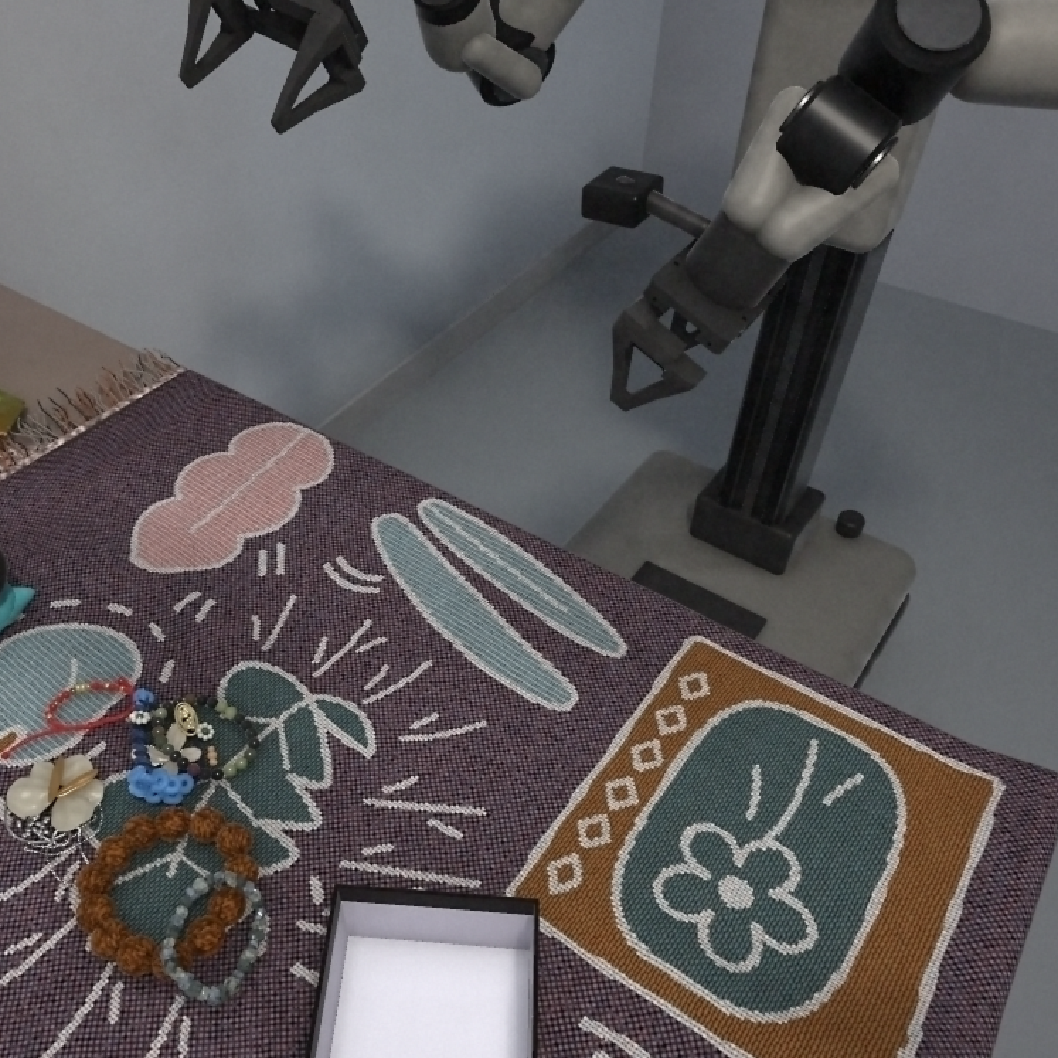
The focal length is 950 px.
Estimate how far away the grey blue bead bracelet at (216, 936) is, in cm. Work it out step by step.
Actual size ≈ 4.9 cm
Endpoints: (171, 918), (256, 952)
Apparent size = sqrt((256 - 171)^2 + (952 - 918)^2) = 92 px
Distance from the camera = focal length * actual size / apparent size = 950 * 4.9 / 92 = 50.6 cm
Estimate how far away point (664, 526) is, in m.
1.52
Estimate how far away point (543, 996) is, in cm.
49.4
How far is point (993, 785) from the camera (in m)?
0.57
